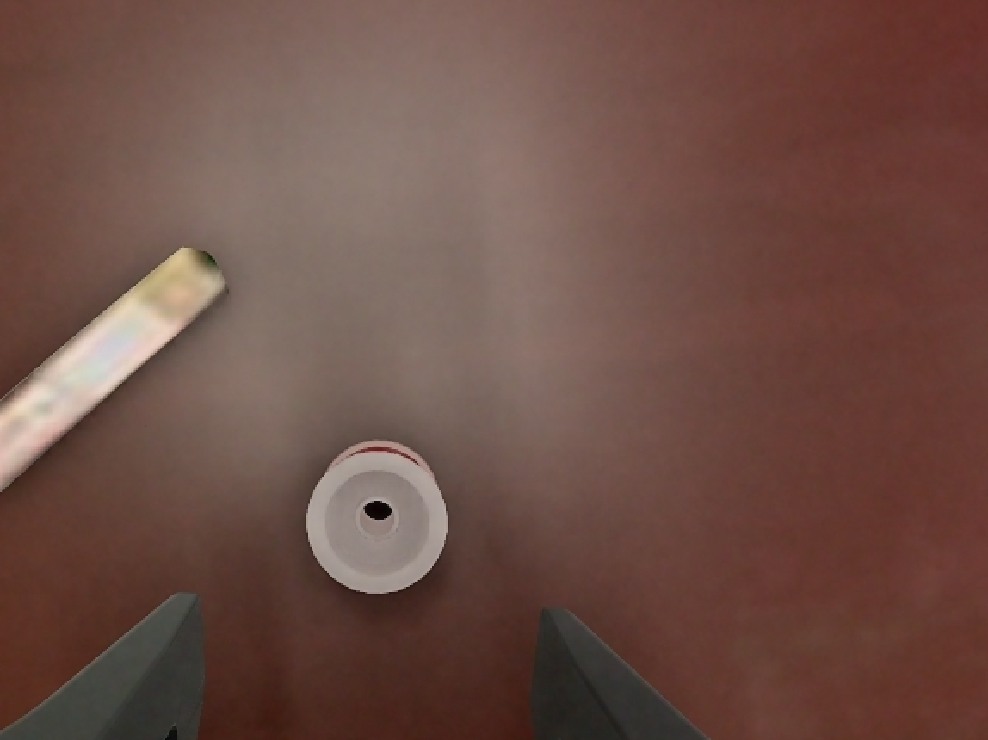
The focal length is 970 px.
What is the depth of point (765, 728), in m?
0.179
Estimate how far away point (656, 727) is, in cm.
7.9
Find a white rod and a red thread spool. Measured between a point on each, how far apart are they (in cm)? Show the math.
White rod: pixel (188, 293), depth ~ 17.9 cm
Red thread spool: pixel (370, 477), depth ~ 16.1 cm
Difference in the image plane ~ 4.6 cm
Depth difference = 17.9 - 16.1 = 1.8 cm
Distance = sqrt(difference in the image plane**2 + depth difference**2) = sqrt(4.6**2 + 1.8**2) = 4.9 cm
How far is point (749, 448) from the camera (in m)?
0.181
